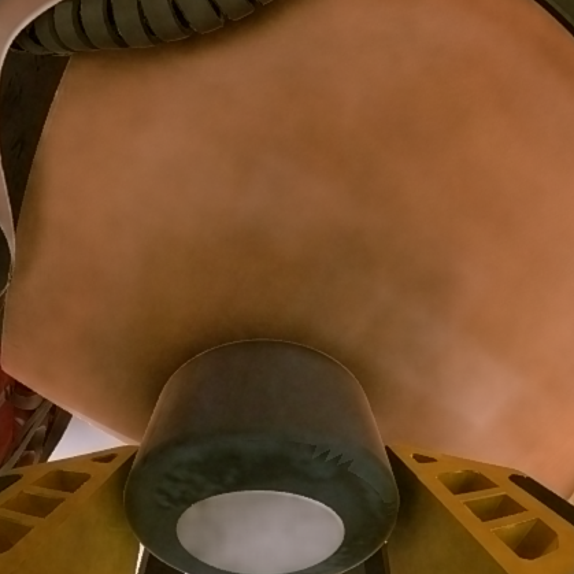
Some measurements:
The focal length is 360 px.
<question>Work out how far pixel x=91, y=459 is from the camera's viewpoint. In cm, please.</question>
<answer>7.1 cm.</answer>
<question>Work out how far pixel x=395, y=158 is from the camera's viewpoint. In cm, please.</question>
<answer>7.7 cm.</answer>
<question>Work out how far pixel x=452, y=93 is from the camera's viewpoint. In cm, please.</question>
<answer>7.1 cm.</answer>
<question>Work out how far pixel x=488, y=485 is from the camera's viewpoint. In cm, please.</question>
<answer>6.1 cm.</answer>
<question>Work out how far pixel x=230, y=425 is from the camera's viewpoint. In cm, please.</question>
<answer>5.9 cm.</answer>
